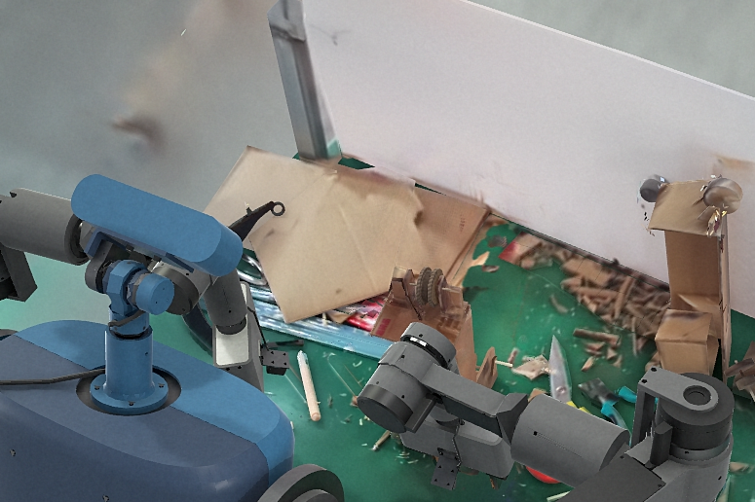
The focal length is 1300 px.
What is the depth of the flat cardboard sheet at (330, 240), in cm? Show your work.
True span ≈ 23.4 cm
Edge pixels: (260, 264), (407, 216)
Span in the image = √((407 − 260)² + (264 − 216)²) = 155 px
Distance = focal length × true span / span in the image = 1300 × 23.4 / 155 = 196.3 cm
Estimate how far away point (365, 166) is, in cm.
207.2
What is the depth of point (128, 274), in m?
1.10
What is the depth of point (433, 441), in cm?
147.8
